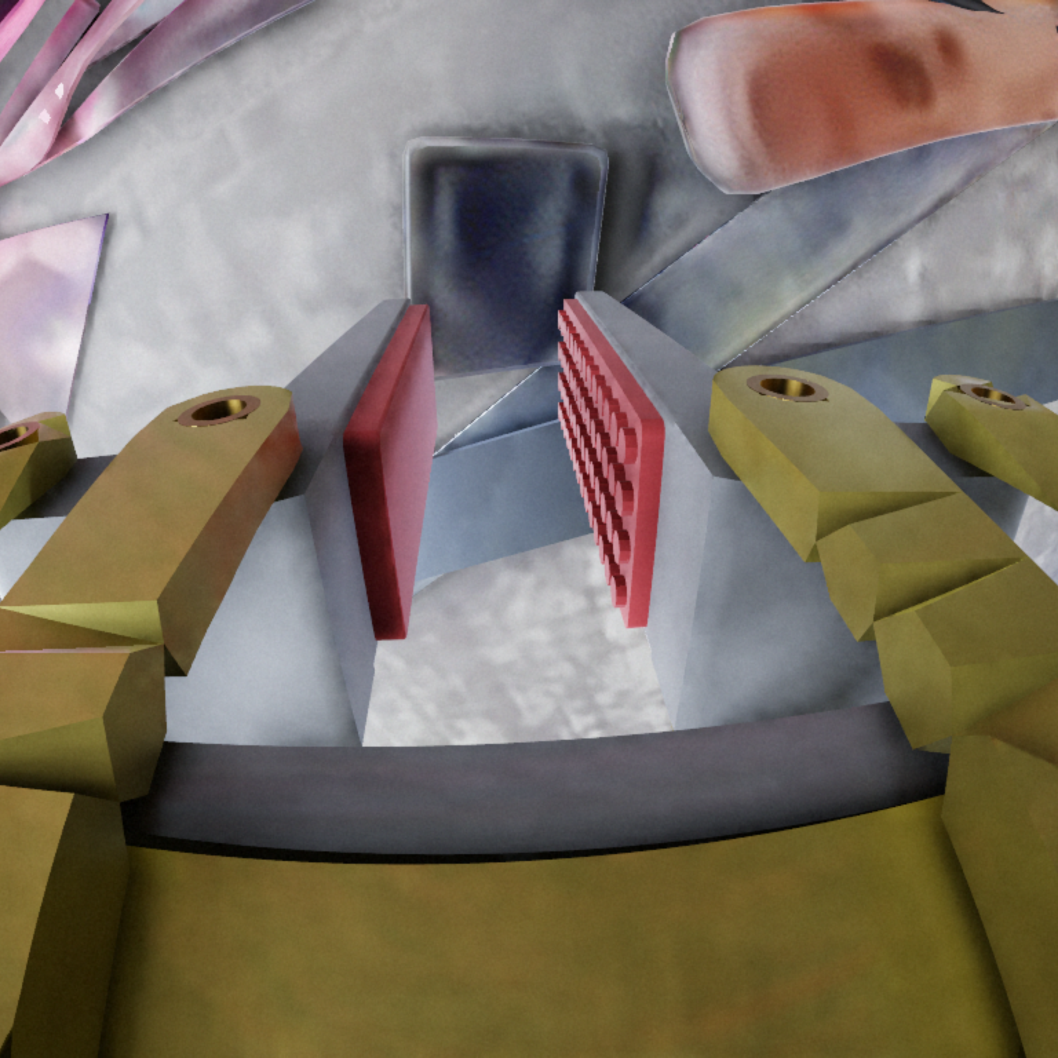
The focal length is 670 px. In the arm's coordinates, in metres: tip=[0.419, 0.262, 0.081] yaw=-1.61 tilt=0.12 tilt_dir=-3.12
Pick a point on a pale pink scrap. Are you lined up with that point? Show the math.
Pale pink scrap: at (2, 347)
Where the gripper would land: (492, 326)
Offset right in the picture ≈ -0.109 m
Offset up in the picture ≈ 0.008 m (measured parallel to the ground, though from here the point appears below the landing spot)
Picture right, in the arm's axes = (cos(yaw), sin(yaw)) = (cos(-1.61), sin(-1.61)) = (-0.039, -0.999)
Picture up, in the arm's axes = (-sin(yaw), cos(yaw)) = (0.999, -0.039)
Move = offset right × picture right + offset up × picture up = -0.109 × (-0.039, -0.999) + 0.008 × (0.999, -0.039) = (0.012, 0.109) m
Goal = tip + move = (0.419, 0.262) + (0.012, 0.109) = (0.431, 0.371) m
Distance to move = √(0.012² + 0.109²) = 0.110 m
Lined up (within 0.02 m)? 0.110 ≥ 0.02, so no
